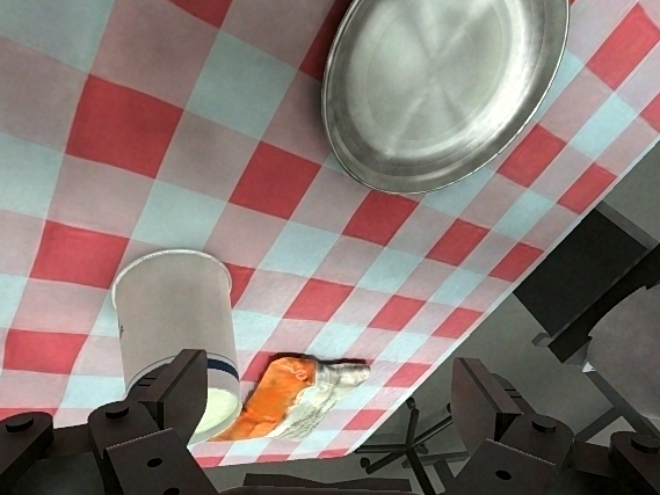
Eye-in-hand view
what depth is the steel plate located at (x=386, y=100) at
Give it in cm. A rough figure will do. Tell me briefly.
Close to 24 cm.
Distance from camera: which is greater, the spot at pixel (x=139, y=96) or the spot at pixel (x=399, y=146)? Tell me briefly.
The spot at pixel (x=399, y=146) is more distant.
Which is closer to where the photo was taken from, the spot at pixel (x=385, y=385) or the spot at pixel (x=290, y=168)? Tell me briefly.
The spot at pixel (x=290, y=168) sits closer.
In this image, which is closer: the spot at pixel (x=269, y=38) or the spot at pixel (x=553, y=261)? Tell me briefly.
Looks like the spot at pixel (x=269, y=38).
